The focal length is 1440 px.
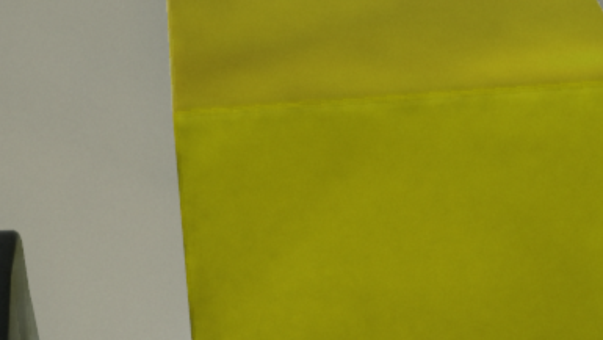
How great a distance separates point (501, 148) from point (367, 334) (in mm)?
14

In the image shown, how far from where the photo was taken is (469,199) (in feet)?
0.26

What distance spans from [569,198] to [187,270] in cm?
2.1

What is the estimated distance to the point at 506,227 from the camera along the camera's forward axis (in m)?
0.08

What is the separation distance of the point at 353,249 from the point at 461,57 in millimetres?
12

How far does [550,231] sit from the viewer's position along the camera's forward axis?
8.0 centimetres

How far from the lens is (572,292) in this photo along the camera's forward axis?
83 millimetres

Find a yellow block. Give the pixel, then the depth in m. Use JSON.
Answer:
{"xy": [400, 215], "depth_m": 0.078}

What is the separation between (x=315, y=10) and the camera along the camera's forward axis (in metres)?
0.08

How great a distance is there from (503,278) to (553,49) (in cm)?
1.3

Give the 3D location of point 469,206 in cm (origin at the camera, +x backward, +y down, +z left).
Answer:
(-7.8, 0.2, -0.9)

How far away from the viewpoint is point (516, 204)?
7.9 cm

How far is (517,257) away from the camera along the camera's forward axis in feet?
0.27

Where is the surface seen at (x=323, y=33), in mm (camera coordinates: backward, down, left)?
(-80, -8, -1)

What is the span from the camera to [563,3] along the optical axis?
8.2 cm
